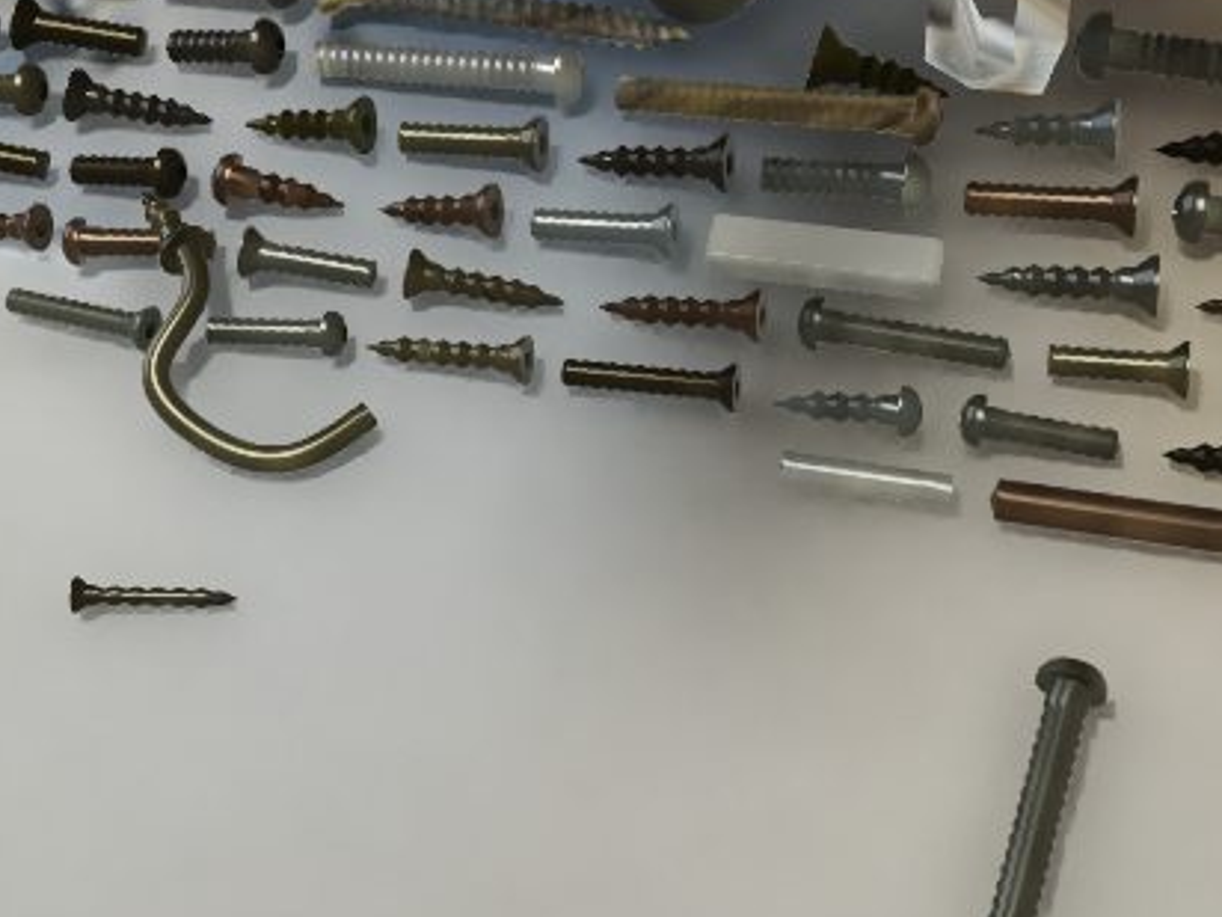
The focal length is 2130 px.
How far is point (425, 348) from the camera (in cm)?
24.8
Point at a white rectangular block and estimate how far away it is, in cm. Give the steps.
Position in the image: (829, 265)
Endpoints: (709, 242), (939, 270)
Size in the image = √((939 - 709)² + (270 - 242)²) = 232 px
Physical size ≈ 2.6 cm
Distance = focal length · physical size / size in the image = 2130 · 2.6 / 232 = 23.9 cm
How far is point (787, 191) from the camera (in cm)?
25.6
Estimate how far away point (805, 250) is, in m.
0.248
